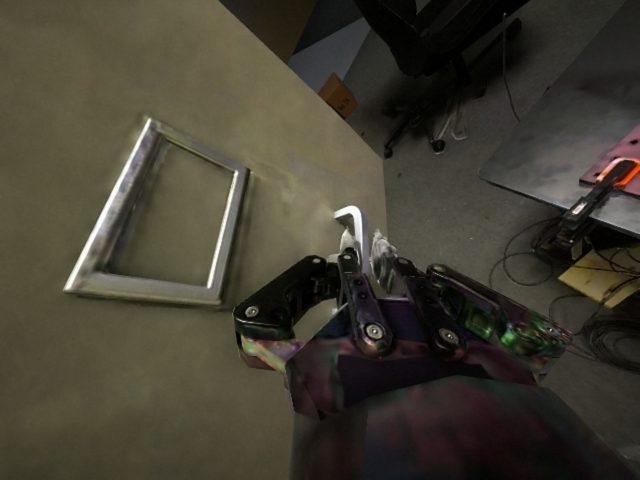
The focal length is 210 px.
In this picture, how far from the camera is the chair seen at 428,32? A rough figure will do.
0.88 m
Let me know the depth of pixel 198,128. A rough figure will do.
0.13 m
Pixel 592,93 is how far from the camera? A rough figure will do.
0.34 m
Say which is nearer to the lens: pixel 581,235 or pixel 220,178.
Pixel 220,178
i need the depth for pixel 11,65
A rough figure will do.
0.08 m
Looking at this photo, what's the depth of pixel 144,438? A rough figure will do.
0.08 m
Quick one: depth of pixel 121,475? A rough figure will do.
0.08 m
